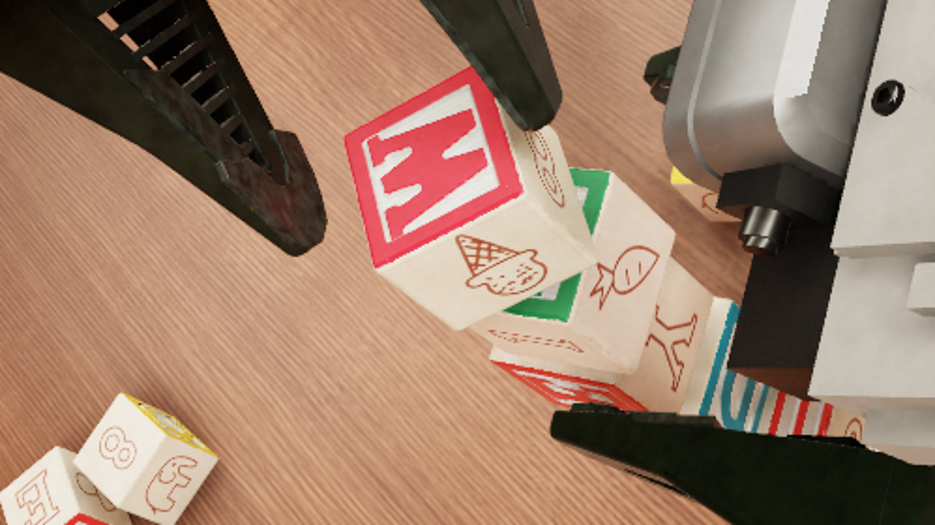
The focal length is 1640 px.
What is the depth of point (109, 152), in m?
0.674
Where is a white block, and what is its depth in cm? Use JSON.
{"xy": [124, 449], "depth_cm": 55.9}
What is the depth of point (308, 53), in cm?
63.1
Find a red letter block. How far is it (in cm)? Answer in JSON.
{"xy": [478, 203], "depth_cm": 27.2}
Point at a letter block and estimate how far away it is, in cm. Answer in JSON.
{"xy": [72, 507], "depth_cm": 56.3}
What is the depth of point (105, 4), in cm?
27.0
